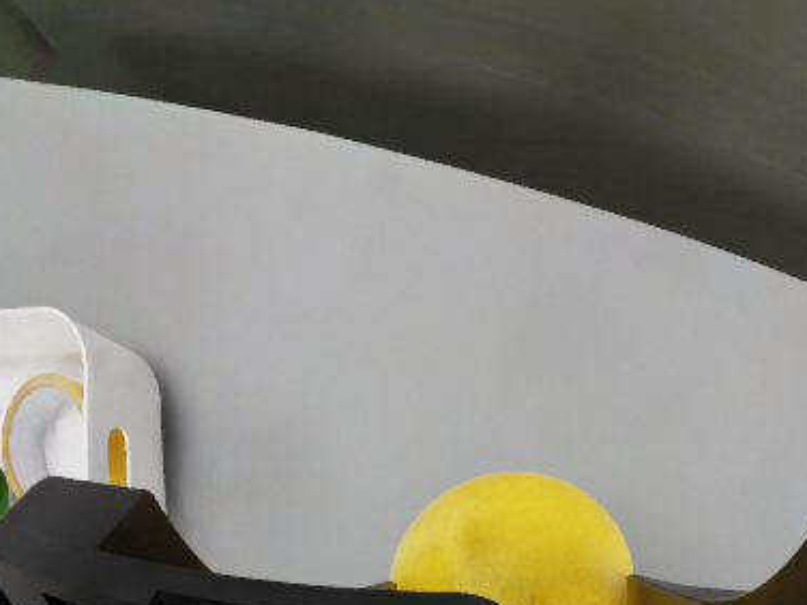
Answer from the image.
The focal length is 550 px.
### The yellow tape roll at pixel (16, 443) right of the gripper?
1) Yes
2) No
2)

### Along the approach direction, how far is the yellow tape roll at pixel (16, 443) past the fingertips?
1) 3.2 centimeters
2) 10.0 centimeters
3) 17.5 centimeters
4) 5.7 centimeters
2)

